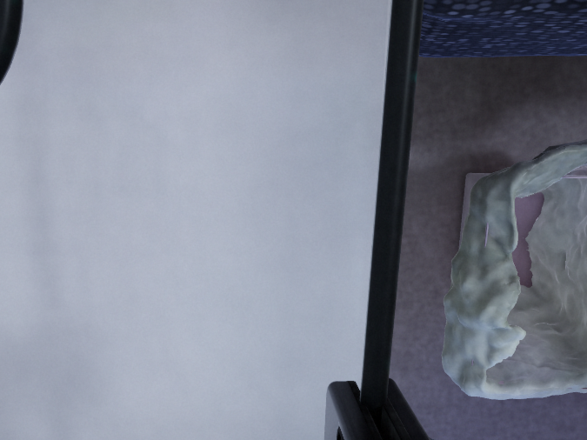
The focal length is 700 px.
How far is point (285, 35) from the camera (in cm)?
31.0
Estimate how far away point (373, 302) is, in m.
0.140
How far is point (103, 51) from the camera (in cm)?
32.2
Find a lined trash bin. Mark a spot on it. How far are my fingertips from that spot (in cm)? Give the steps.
Where the fingertips would meet: pixel (357, 416), depth ~ 16.7 cm
Lined trash bin: pixel (581, 216), depth ~ 84.8 cm
Forward = object depth - fingertip depth = 84.8 - 16.7 = 68.1 cm
Right of the fingertips ~ 39.8 cm
Down from the fingertips ~ -12.8 cm
Straight-line distance = sqrt(forward**2 + right**2 + down**2) = sqrt(68.1**2 + 39.8**2 + (-12.8)**2) = 79.9 cm
